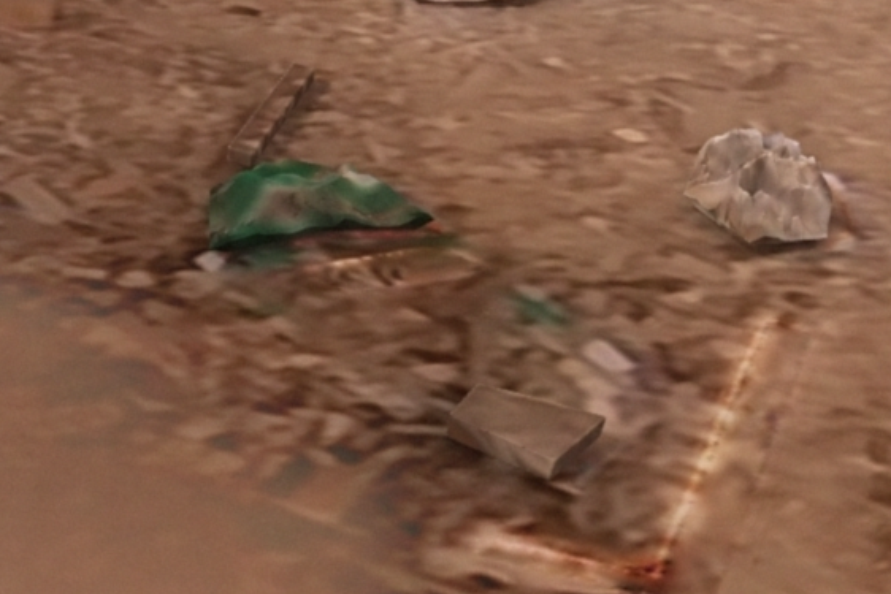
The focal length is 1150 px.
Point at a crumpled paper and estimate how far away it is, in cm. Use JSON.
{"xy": [753, 198], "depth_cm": 42.4}
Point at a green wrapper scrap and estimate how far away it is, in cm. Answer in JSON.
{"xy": [362, 205], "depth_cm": 38.6}
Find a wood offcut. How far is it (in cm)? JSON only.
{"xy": [497, 423], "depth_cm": 31.4}
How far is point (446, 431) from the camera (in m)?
0.317
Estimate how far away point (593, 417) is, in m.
0.324
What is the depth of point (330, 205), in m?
0.374
